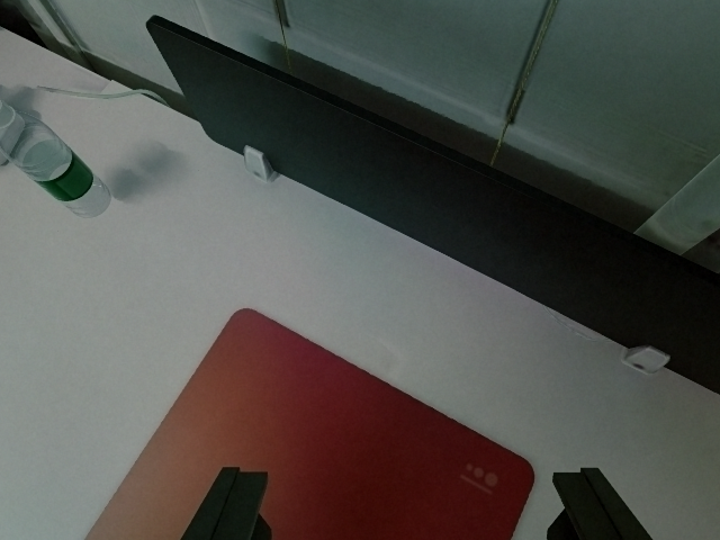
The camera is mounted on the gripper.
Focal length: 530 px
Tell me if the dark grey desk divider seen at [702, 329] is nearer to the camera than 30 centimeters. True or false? False.
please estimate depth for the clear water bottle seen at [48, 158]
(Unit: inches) Around 25.9 inches.
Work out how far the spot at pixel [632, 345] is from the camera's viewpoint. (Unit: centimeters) Around 67.9 centimeters.
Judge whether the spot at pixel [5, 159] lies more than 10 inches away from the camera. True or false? True.
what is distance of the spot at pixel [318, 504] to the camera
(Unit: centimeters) Around 65.1 centimeters.
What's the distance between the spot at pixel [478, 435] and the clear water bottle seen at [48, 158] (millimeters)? Around 629 millimeters.
